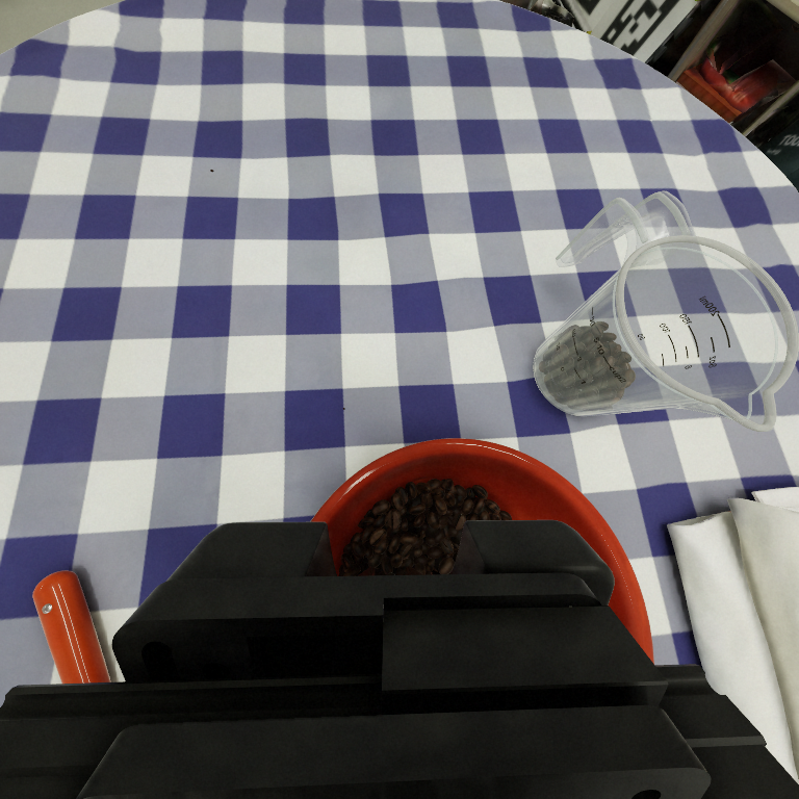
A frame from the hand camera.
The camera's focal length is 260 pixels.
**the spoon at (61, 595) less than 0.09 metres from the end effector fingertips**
No.

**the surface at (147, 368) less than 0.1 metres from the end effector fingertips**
No.

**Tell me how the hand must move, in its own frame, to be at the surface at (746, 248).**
Right: 0.320 metres, up: 0.191 metres, forward: 0.144 metres.

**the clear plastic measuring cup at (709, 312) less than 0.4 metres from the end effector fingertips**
Yes.

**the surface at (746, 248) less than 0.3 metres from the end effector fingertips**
No.

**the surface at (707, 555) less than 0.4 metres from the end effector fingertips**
Yes.

